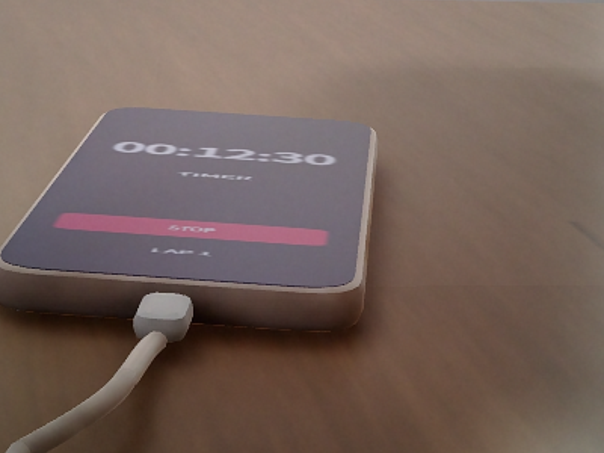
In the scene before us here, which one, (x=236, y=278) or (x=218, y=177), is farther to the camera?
(x=218, y=177)

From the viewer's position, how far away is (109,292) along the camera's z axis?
0.38 metres

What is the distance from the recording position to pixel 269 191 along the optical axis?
44.6 cm

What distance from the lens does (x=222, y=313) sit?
0.38m

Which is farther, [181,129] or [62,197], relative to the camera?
[181,129]

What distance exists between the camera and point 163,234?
0.41m

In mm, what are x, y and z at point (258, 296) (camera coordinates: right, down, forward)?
(-8, 14, 374)

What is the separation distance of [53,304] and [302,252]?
5.4cm

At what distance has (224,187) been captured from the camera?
1.464 feet

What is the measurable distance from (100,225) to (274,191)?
0.05 meters

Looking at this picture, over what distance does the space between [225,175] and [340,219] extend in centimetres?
4.4

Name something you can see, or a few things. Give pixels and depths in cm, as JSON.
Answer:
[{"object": "white cable plug", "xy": [177, 316], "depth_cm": 36.0}, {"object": "smartphone", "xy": [159, 189], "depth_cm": 44.2}]

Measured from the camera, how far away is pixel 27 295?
14.83 inches

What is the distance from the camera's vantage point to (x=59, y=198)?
0.43m

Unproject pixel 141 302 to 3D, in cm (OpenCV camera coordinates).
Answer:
(-3.1, 1.5, 36.8)

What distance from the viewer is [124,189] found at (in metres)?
0.44

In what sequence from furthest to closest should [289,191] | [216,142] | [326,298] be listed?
[216,142], [289,191], [326,298]
